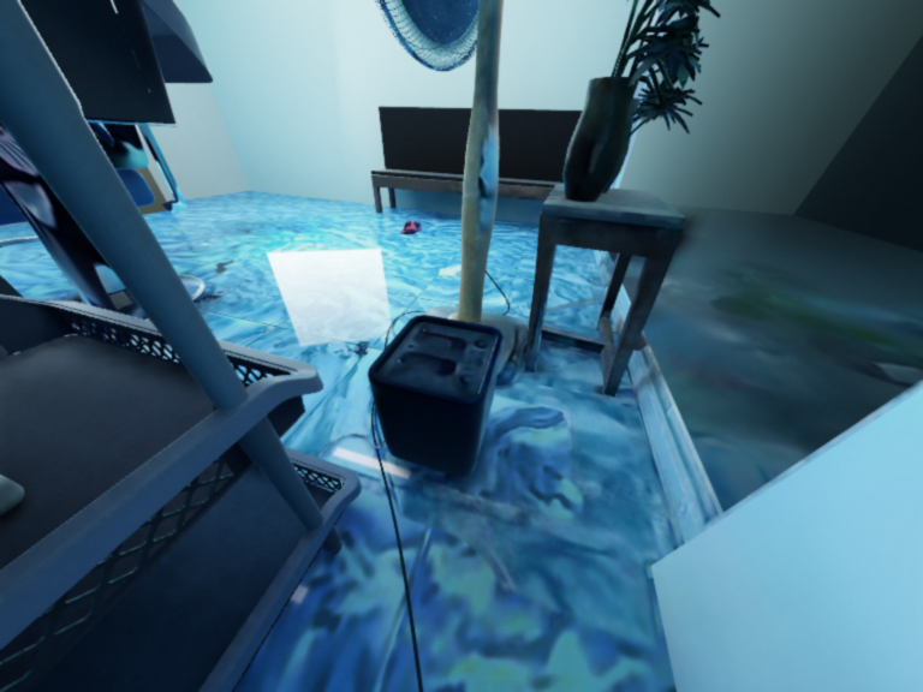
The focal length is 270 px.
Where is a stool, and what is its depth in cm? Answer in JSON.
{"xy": [612, 219], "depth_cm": 52.9}
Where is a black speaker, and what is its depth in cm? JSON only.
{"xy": [438, 406], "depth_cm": 43.3}
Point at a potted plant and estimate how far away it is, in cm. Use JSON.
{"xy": [600, 109], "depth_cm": 50.0}
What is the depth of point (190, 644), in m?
0.364
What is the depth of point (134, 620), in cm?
37.9
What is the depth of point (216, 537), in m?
0.461
